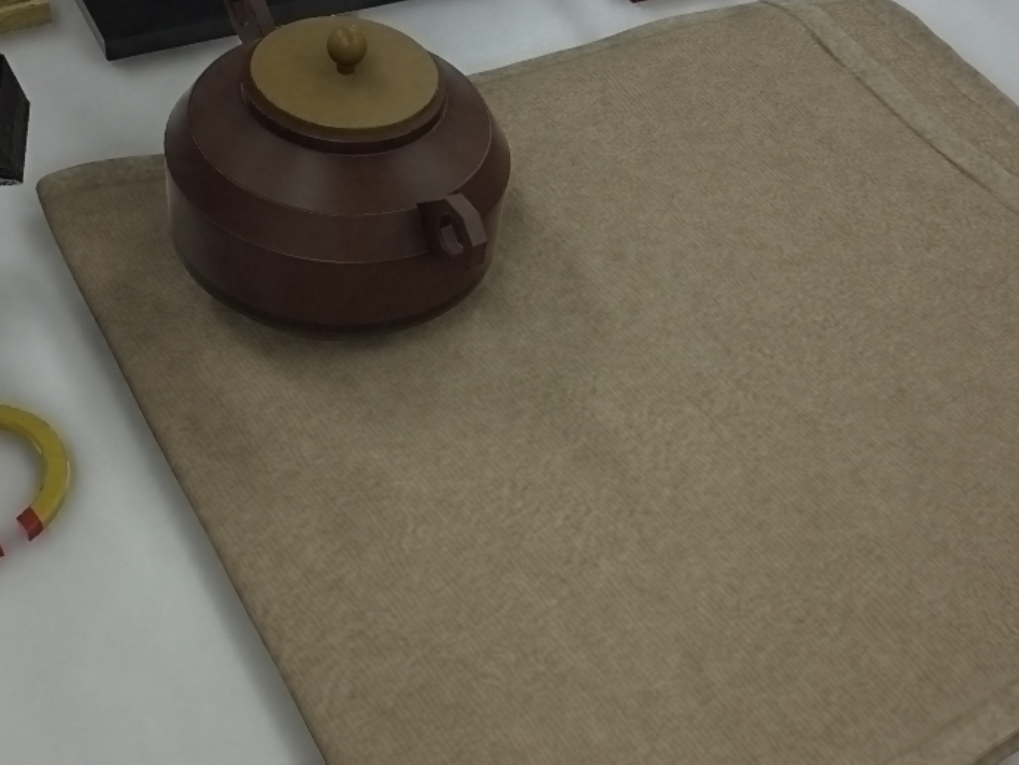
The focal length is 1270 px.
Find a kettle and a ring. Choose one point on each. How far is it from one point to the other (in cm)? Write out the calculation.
Kettle: pixel (362, 202), depth ≈ 39.0 cm
Ring: pixel (41, 509), depth ≈ 37.7 cm
Gap across the image ≈ 13.2 cm
Depth gap = 39.0 - 37.7 = 1.3 cm
Distance = sqrt(gap across the image^2 + depth gap^2) = sqrt(13.2^2 + 1.3^2) = 13.3 cm
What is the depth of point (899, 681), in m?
0.374
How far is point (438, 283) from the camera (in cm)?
41.6
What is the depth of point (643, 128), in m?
0.526
